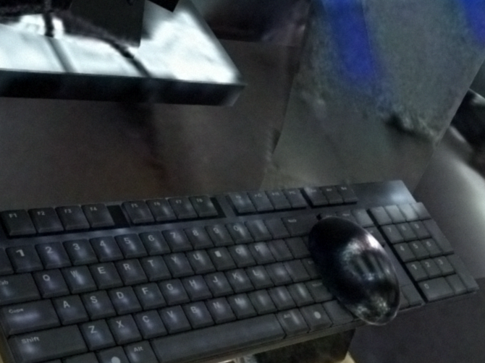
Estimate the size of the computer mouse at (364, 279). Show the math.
Real size ~ 9.1 cm
Edges: (319, 219), (393, 318)
Size in pixels = sqrt((393 - 319)**2 + (318 - 219)**2) = 124 px
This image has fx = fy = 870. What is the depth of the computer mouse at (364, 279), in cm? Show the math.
Distance from the camera = focal length * real size / size in pixels = 870 * 9.1 / 124 = 63.8 cm
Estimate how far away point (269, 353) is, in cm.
64.1
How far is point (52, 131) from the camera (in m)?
1.92
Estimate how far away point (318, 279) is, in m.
0.64
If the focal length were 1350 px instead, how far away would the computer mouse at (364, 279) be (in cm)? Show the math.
Distance from the camera = focal length * real size / size in pixels = 1350 * 9.1 / 124 = 99.1 cm
